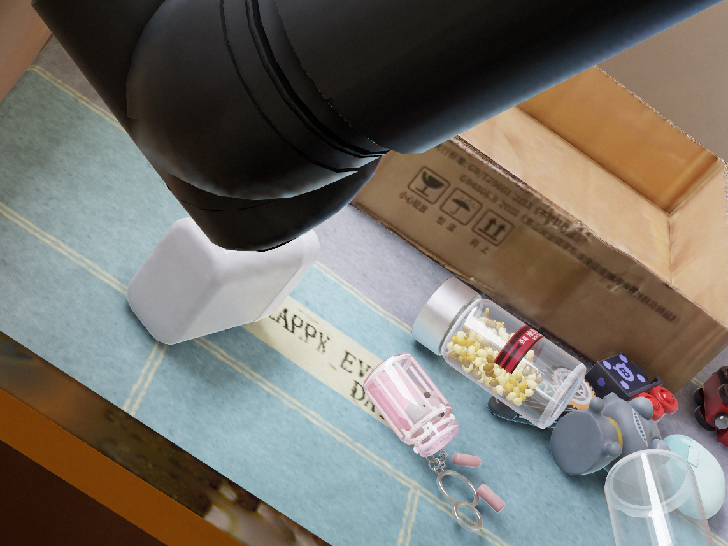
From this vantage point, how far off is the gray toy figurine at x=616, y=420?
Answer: 0.994 m.
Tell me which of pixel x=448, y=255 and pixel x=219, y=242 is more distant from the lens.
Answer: Pixel x=448, y=255.
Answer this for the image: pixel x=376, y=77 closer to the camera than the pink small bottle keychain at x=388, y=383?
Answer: Yes.
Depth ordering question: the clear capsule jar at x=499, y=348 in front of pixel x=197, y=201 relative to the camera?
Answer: No.
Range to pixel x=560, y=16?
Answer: 0.466 m.
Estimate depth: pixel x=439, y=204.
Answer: 1.048 m.
